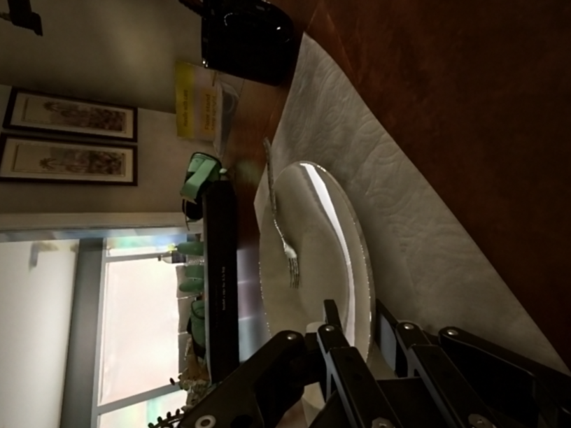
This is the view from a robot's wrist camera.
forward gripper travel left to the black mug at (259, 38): 0.138 m
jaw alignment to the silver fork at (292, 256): 0.043 m to the left, then 0.010 m up
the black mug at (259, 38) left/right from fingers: 0.078 m to the left
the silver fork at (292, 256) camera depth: 0.291 m
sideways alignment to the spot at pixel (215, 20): 0.119 m to the left
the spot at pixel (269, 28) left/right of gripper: Left
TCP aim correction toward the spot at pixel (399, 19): 0.033 m to the right, then 0.193 m up
